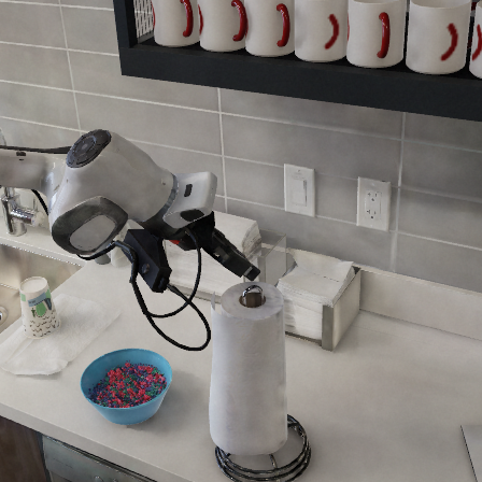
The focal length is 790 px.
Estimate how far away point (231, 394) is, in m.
1.28
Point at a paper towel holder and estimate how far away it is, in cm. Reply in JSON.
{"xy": [291, 420], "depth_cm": 143.6}
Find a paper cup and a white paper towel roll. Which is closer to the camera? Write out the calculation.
Paper cup: pixel (43, 314), depth ≈ 171.6 cm
White paper towel roll: pixel (236, 382), depth ≈ 126.9 cm
Compare the depths: 126.9 < 171.6
Answer: white paper towel roll
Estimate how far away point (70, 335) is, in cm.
173.7
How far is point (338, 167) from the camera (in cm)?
162.2
